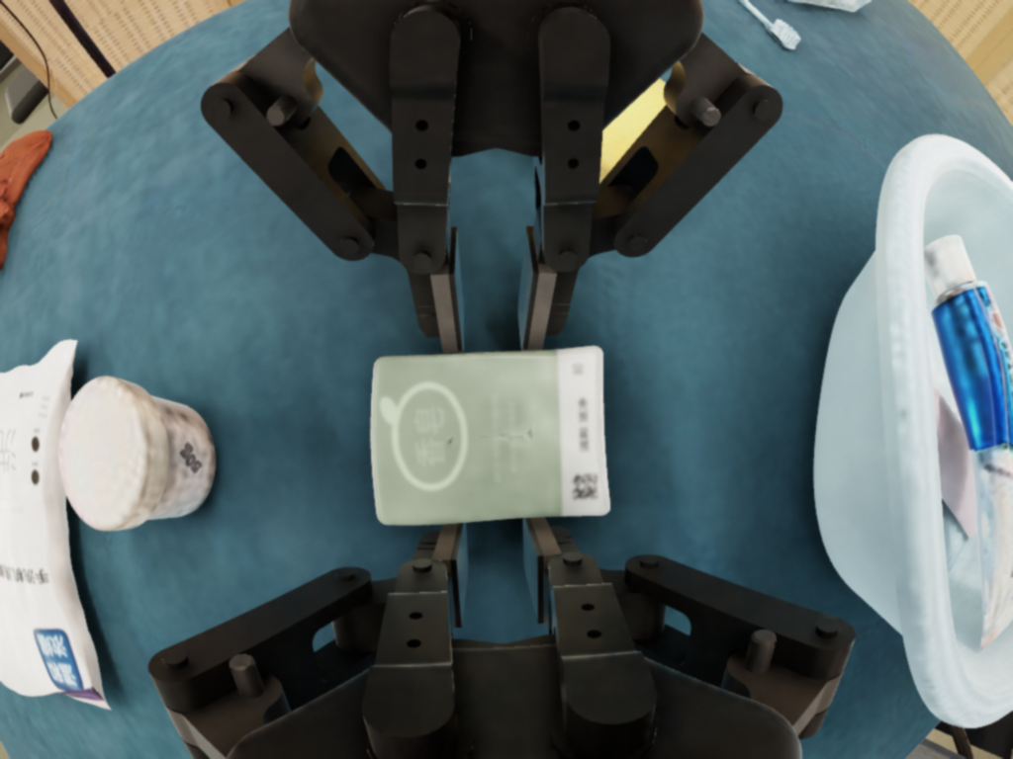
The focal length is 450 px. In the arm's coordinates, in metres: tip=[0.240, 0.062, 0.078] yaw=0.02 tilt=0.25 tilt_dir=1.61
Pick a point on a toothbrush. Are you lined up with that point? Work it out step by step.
Toothbrush: at (778, 29)
Where the gripper would land: (495, 542)
Error right in the picture ≈ 0.223 m
Error up in the picture ≈ 0.322 m
Picture right, in the arm's axes = (cos(yaw), sin(yaw)) = (cos(0.02), sin(0.02)) = (1.000, 0.020)
Picture up, in the arm's axes = (-sin(yaw), cos(yaw)) = (-0.020, 1.000)
Move = error right × picture right + error up × picture up = 0.223 × (1.000, 0.020) + 0.322 × (-0.020, 1.000) = (0.217, 0.326) m
Target = tip + move = (0.240, 0.062) + (0.217, 0.326) = (0.457, 0.388) m
Length of the move = √(0.217² + 0.326²) = 0.392 m
Lined up (within 0.02 m)? 0.392 ≥ 0.02, so no
